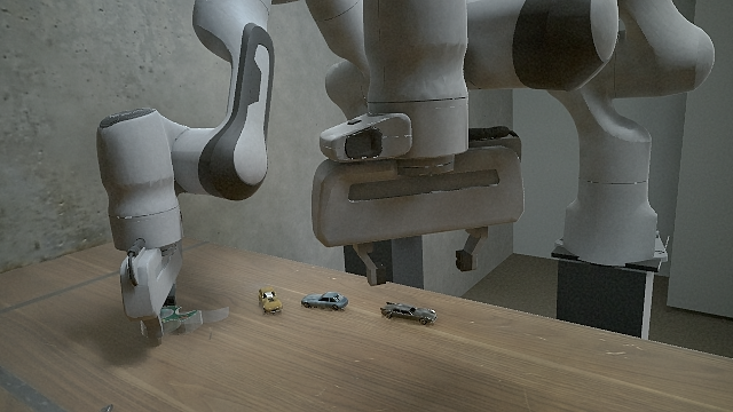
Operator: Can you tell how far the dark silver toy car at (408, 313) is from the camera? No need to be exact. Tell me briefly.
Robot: Measured from the camera, the dark silver toy car at (408, 313) is 67 cm away.
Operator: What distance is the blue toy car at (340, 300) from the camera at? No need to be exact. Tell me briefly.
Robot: In this image, the depth of the blue toy car at (340, 300) is roughly 73 cm.
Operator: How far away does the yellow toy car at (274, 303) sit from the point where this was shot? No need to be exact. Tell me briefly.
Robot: From the viewpoint of this photo, the yellow toy car at (274, 303) is 73 cm away.
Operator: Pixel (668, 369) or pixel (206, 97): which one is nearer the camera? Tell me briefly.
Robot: Of pixel (668, 369) and pixel (206, 97), the lower depth value goes to pixel (668, 369).
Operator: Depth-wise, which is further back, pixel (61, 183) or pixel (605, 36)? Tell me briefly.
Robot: Of the pair pixel (61, 183) and pixel (605, 36), the one farther out is pixel (61, 183).
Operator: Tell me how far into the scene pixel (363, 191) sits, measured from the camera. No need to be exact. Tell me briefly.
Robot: Relative to the camera, pixel (363, 191) sits at a depth of 42 cm.
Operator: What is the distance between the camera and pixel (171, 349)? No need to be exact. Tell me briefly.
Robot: Measured from the camera, pixel (171, 349) is 64 cm away.
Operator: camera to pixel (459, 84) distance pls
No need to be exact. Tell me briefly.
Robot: The distance from the camera to pixel (459, 84) is 40 cm.
